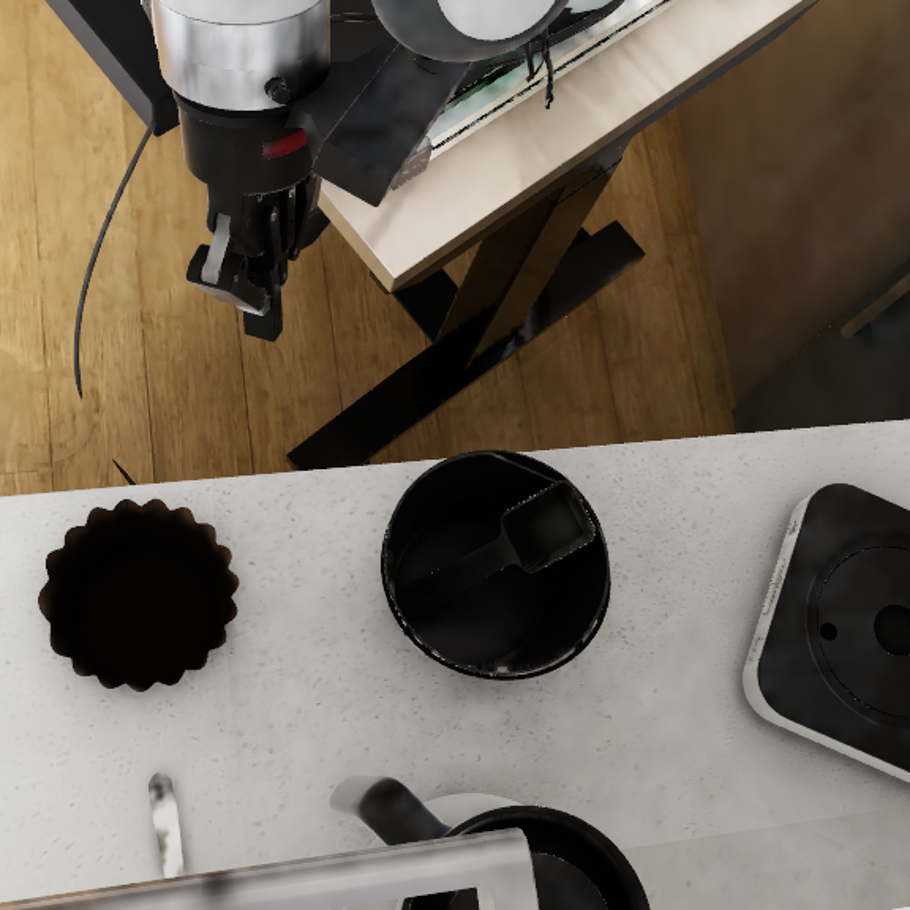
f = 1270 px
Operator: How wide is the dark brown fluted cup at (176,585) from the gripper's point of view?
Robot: 0.113 metres.
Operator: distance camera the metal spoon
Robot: 0.774 metres.
